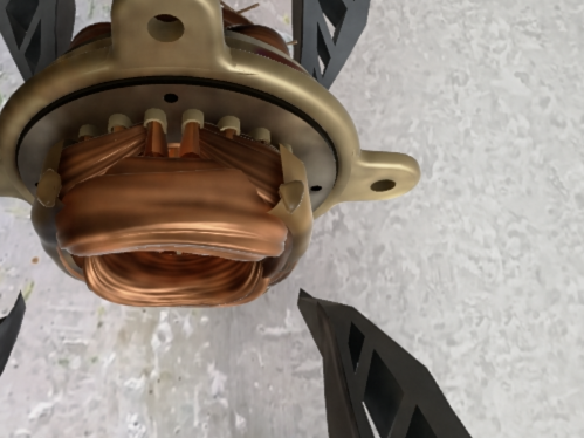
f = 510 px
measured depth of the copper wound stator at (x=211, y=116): 11.6 cm
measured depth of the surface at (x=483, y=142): 39.4 cm
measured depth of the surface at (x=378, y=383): 12.5 cm
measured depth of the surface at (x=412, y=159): 15.0 cm
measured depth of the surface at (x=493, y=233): 38.6 cm
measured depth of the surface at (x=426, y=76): 39.3 cm
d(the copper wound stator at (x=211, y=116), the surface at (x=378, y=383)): 7.2 cm
